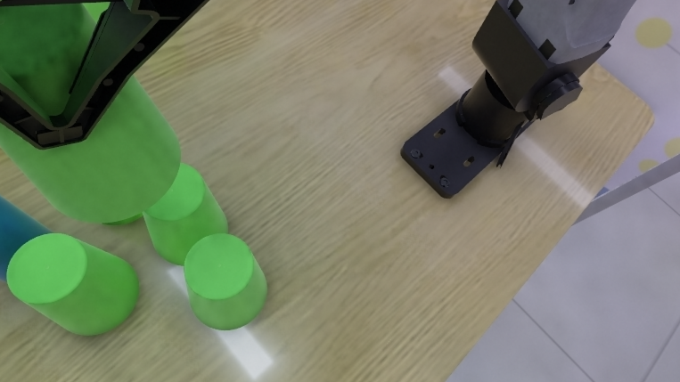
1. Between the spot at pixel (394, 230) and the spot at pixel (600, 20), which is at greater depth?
The spot at pixel (394, 230)
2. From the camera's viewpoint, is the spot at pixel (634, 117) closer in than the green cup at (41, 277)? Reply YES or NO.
NO
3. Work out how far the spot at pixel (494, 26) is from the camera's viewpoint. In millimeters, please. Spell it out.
Three hundred twenty-seven millimetres
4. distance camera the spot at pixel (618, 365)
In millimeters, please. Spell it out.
One thousand one hundred forty-nine millimetres
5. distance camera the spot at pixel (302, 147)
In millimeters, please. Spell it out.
Four hundred thirteen millimetres
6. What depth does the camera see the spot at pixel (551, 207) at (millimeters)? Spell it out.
Four hundred thirty-one millimetres
